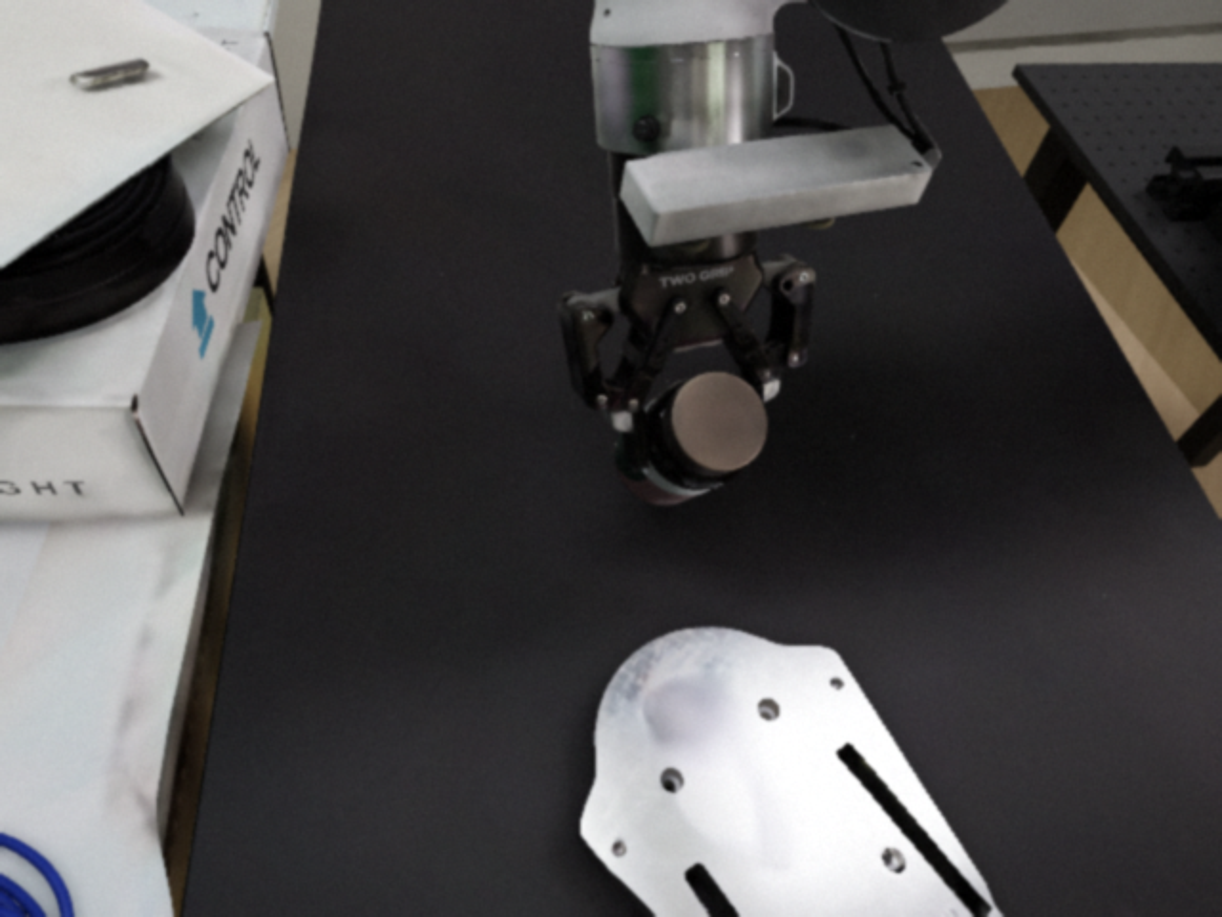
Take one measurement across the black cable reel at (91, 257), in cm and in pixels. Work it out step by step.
Real size ≈ 5.9 cm
Edges: (68, 223), (125, 307)
Apparent size = √((125 - 68)² + (307 - 223)²) = 102 px
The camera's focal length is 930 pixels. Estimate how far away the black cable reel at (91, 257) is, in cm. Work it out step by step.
Depth = focal length × real size / apparent size = 930 × 5.9 / 102 = 53.8 cm
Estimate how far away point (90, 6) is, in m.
0.646
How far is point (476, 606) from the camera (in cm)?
58.5
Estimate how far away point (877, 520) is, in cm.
65.4
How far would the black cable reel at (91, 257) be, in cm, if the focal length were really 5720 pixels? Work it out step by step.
Depth = focal length × real size / apparent size = 5720 × 5.9 / 102 = 330.9 cm
